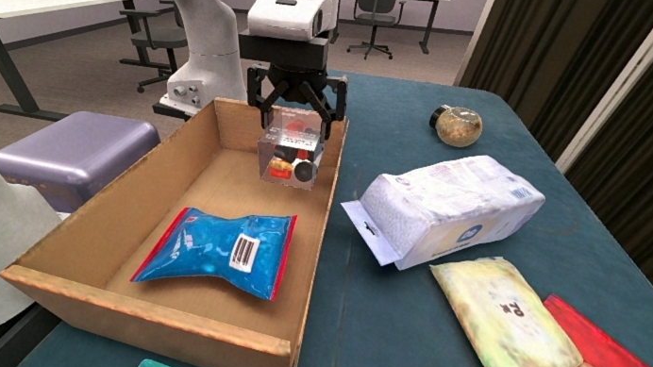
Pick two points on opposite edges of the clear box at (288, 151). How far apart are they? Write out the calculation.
Physical size ~ 13.2 cm
Edge pixels: (282, 184), (298, 108)
Apparent size = sqrt((298 - 282)**2 + (184 - 108)**2) = 78 px
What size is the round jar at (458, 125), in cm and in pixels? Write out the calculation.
Physical size ~ 9.0 cm
Edge pixels: (452, 145), (465, 108)
Apparent size = sqrt((465 - 452)**2 + (145 - 108)**2) = 39 px
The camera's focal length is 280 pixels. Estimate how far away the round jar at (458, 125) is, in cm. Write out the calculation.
Distance from the camera = focal length * physical size / apparent size = 280 * 9.0 / 39 = 64.6 cm
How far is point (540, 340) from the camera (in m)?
0.28
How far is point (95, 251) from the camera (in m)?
0.31
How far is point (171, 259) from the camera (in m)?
0.32
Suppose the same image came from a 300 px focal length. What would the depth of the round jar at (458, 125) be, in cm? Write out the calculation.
Distance from the camera = focal length * physical size / apparent size = 300 * 9.0 / 39 = 69.2 cm
